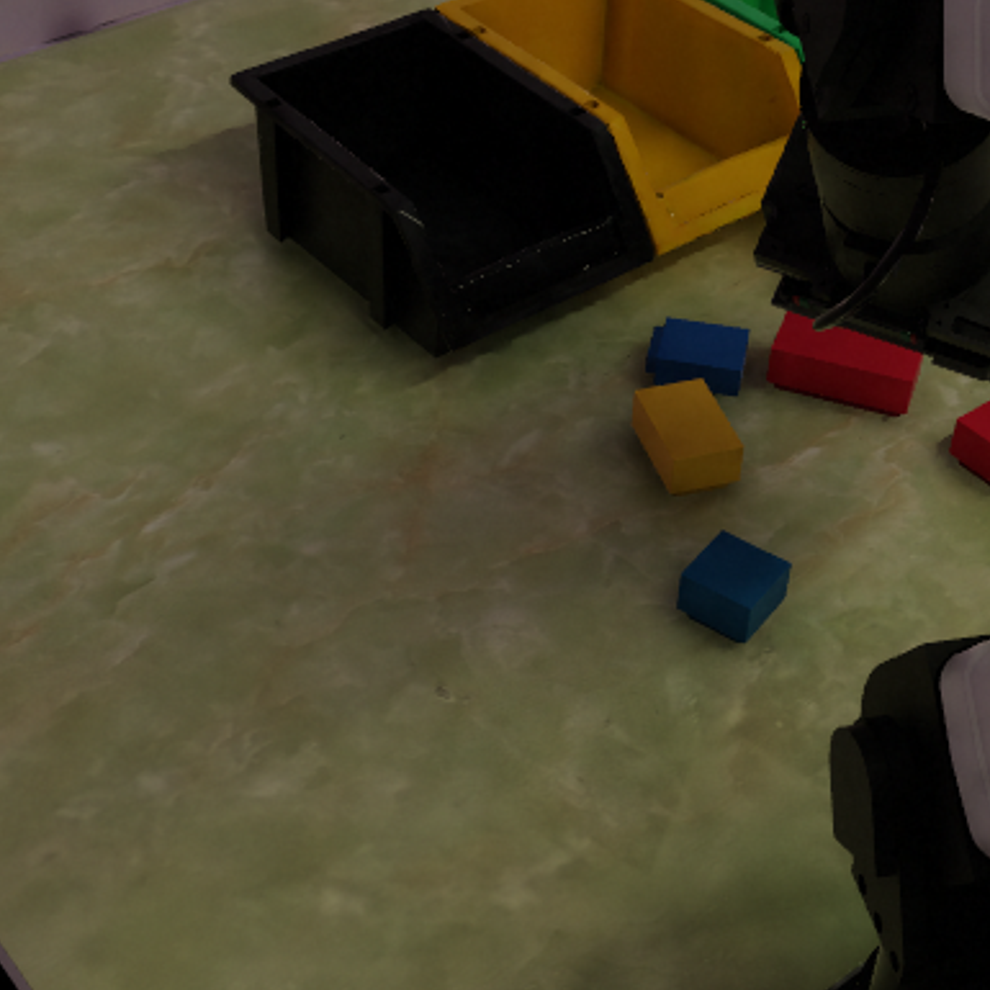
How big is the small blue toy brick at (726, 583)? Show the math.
True size ≈ 3.8 cm
Edges: (689, 563), (775, 609)
Size in the image = √((775 - 689)² + (609 - 563)²) = 98 px
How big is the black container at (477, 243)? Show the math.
True size ≈ 16.9 cm
Edges: (275, 238), (596, 117)
Size in the image = √((596 - 275)² + (238 - 117)²) = 343 px
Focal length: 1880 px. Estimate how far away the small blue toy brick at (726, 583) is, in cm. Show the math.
Distance = focal length · true size / size in the image = 1880 · 3.8 / 98 = 72.9 cm
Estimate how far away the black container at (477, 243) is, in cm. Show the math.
Distance = focal length · true size / size in the image = 1880 · 16.9 / 343 = 92.6 cm
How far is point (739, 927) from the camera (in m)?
0.633
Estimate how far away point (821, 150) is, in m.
0.524
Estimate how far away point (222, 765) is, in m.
0.681
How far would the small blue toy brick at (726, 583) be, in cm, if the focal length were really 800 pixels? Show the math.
Distance = focal length · true size / size in the image = 800 · 3.8 / 98 = 31.0 cm
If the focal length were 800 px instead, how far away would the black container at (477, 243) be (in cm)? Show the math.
Distance = focal length · true size / size in the image = 800 · 16.9 / 343 = 39.4 cm
